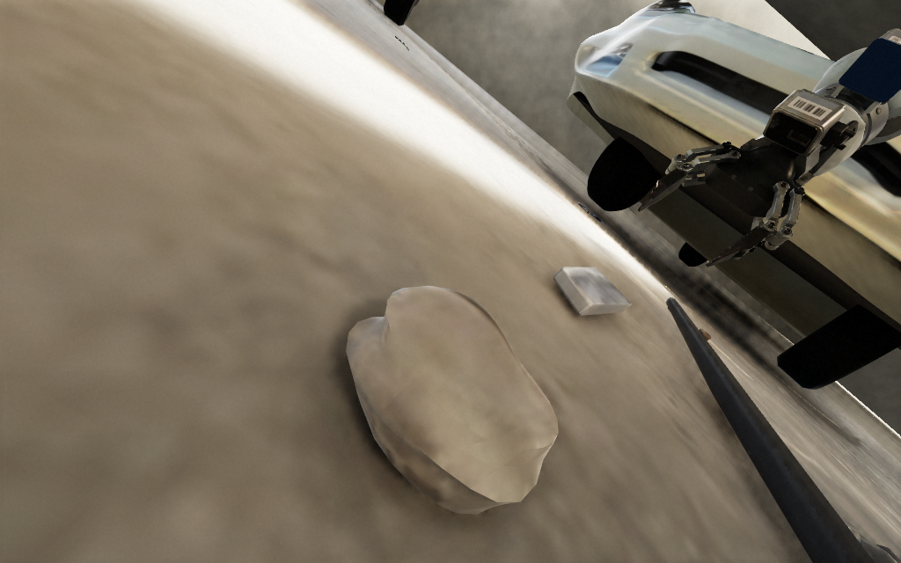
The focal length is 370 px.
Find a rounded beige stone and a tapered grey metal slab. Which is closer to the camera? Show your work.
Rounded beige stone: pixel (467, 410), depth ≈ 8.7 cm
Tapered grey metal slab: pixel (589, 296), depth ≈ 31.1 cm
Comparison: 8.7 < 31.1
Answer: rounded beige stone
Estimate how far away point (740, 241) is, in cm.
33.6
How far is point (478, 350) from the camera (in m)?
0.107
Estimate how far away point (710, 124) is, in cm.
137.6
